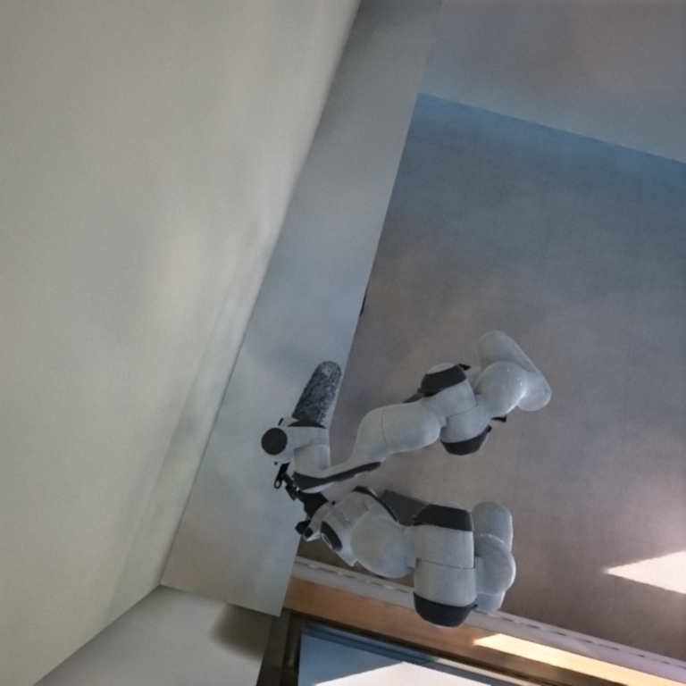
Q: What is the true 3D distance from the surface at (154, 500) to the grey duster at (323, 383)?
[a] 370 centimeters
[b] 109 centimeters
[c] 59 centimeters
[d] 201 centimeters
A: c
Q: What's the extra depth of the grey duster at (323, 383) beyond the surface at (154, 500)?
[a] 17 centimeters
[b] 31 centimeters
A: b
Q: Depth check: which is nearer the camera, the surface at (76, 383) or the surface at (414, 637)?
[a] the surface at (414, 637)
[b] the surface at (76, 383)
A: b
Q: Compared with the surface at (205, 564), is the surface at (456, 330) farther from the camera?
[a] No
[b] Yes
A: b
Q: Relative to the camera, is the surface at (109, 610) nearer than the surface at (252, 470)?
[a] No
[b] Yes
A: b
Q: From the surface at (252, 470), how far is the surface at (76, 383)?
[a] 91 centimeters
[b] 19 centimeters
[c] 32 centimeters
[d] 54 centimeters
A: a
